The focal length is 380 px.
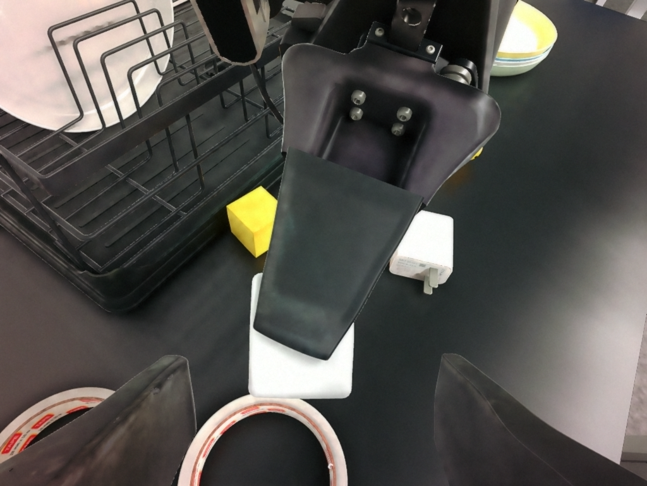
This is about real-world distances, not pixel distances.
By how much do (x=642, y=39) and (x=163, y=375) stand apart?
83.9 centimetres

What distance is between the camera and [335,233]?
9.5cm

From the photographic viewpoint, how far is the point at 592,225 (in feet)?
1.20

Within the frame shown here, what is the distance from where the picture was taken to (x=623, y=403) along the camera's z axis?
269 millimetres

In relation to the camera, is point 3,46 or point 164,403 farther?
point 3,46

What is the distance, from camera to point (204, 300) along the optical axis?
286 millimetres

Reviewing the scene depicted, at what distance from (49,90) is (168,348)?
24.7cm

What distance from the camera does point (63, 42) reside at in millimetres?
317

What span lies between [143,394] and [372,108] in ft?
0.27

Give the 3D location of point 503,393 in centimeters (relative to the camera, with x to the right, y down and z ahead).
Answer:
(3.4, 2.9, 7.2)

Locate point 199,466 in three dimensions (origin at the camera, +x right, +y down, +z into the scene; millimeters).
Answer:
(-70, 127, 216)

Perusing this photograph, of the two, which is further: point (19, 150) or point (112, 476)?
point (19, 150)

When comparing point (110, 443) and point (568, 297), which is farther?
point (568, 297)

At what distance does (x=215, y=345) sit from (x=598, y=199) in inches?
15.45

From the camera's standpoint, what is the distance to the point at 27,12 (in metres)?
0.29

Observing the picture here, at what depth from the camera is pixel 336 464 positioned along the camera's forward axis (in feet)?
0.71

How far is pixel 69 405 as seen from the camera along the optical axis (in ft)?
0.74
